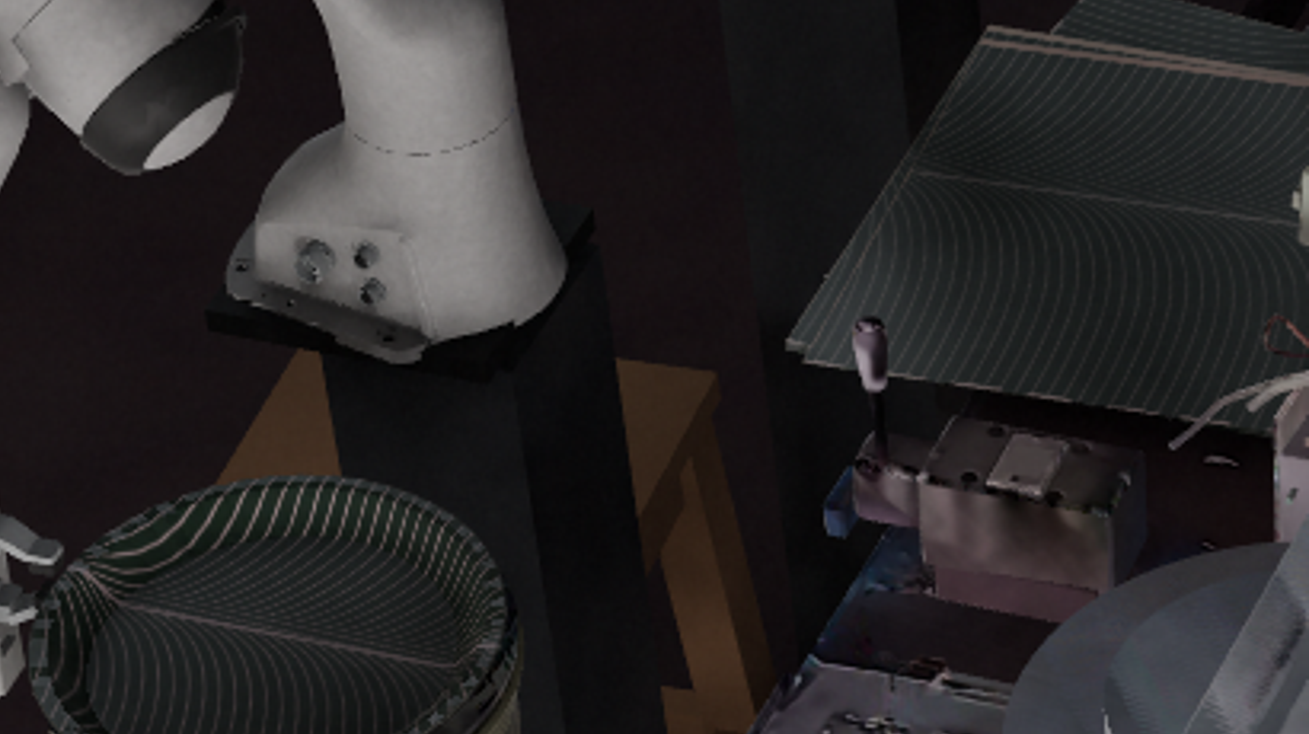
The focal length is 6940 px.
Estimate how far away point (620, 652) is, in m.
4.713
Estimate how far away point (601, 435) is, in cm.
461.2
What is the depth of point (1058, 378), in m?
4.403
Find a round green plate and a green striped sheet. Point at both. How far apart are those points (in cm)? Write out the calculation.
Round green plate: at (202, 627), depth ≈ 426.7 cm
Green striped sheet: at (838, 285), depth ≈ 451.2 cm
Gap across the image ≈ 46.6 cm
Depth gap = 451.2 - 426.7 = 24.5 cm
Distance = sqrt(gap across the image^2 + depth gap^2) = sqrt(46.6^2 + 24.5^2) = 52.6 cm
